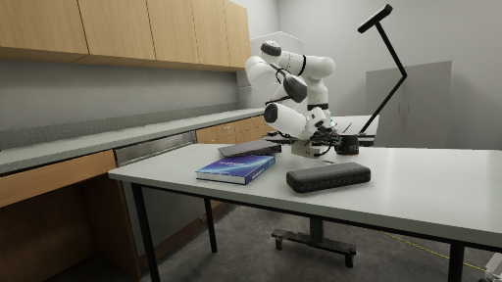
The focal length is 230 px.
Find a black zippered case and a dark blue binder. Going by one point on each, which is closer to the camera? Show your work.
Black zippered case: pixel (324, 180), depth: about 61.0 cm
Dark blue binder: pixel (240, 152), depth: about 96.7 cm
Depths: 61.0 < 96.7
Answer: black zippered case
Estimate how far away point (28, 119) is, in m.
1.394
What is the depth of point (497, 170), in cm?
64.2
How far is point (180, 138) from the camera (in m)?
1.571
